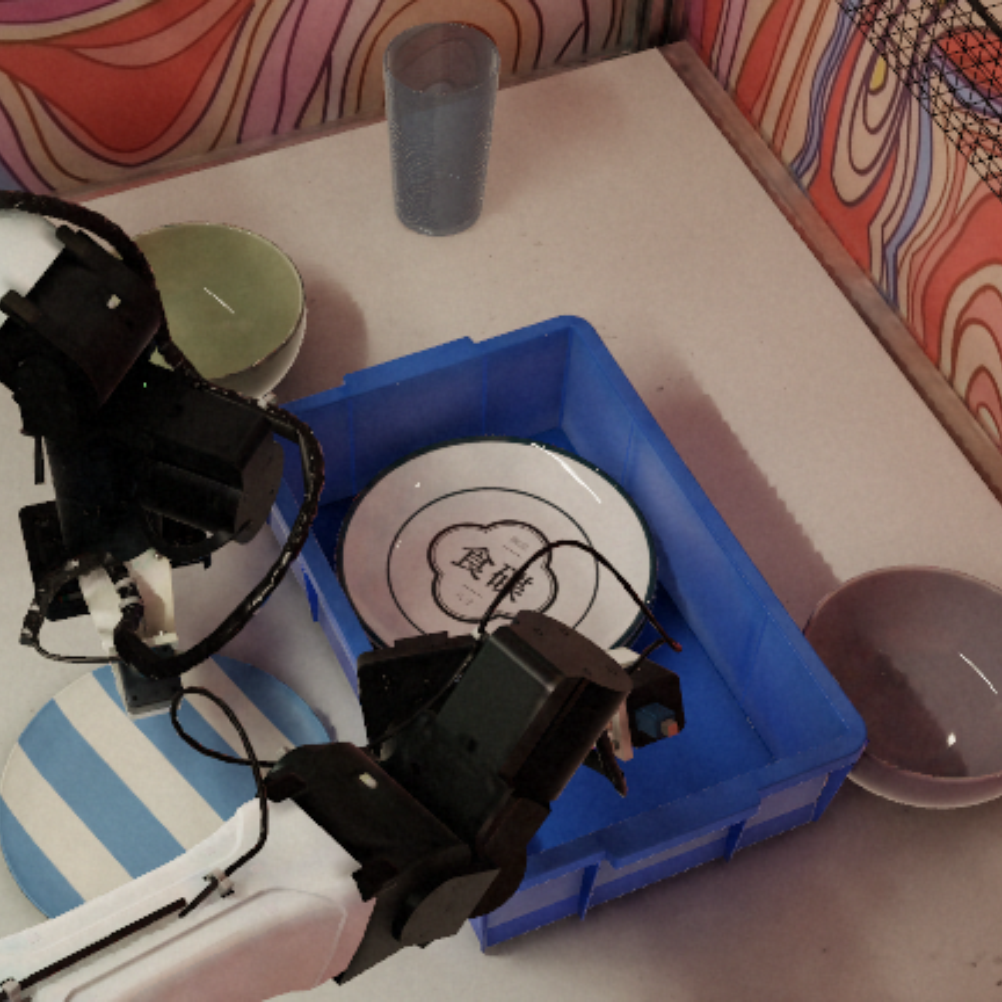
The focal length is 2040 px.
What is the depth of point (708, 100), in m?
1.625
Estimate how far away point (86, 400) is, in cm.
102.7
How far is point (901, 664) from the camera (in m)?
1.250
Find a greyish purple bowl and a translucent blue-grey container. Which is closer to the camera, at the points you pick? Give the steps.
Greyish purple bowl: at (942, 671), depth ~ 124.6 cm
Translucent blue-grey container: at (441, 68), depth ~ 147.9 cm
Comparison: 124.6 < 147.9
Closer: greyish purple bowl
